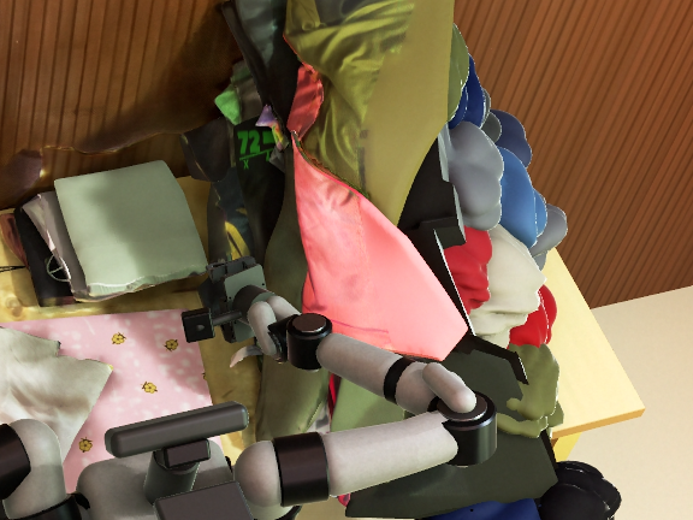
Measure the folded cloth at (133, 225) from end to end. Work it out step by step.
Actual size ~ 20.4 cm
Endpoints: (71, 241), (189, 212)
Apparent size = sqrt((189 - 71)**2 + (241 - 212)**2) = 122 px
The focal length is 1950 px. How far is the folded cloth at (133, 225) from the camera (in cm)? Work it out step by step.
Distance from the camera = focal length * actual size / apparent size = 1950 * 20.4 / 122 = 326.1 cm
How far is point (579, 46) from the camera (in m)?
3.453
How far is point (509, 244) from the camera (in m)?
3.032
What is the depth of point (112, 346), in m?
3.054
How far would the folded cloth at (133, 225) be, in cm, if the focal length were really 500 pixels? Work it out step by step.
Distance from the camera = focal length * actual size / apparent size = 500 * 20.4 / 122 = 83.6 cm
